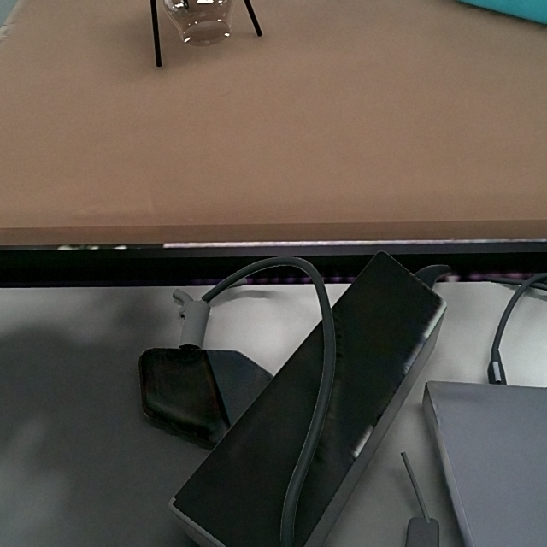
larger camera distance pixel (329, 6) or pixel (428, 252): pixel (329, 6)
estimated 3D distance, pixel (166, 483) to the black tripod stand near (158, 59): 43.6 centimetres
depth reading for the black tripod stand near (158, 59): 65.2 centimetres
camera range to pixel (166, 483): 40.9 centimetres
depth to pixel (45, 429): 44.2 centimetres
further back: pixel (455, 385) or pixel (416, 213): pixel (416, 213)
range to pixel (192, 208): 52.5 centimetres
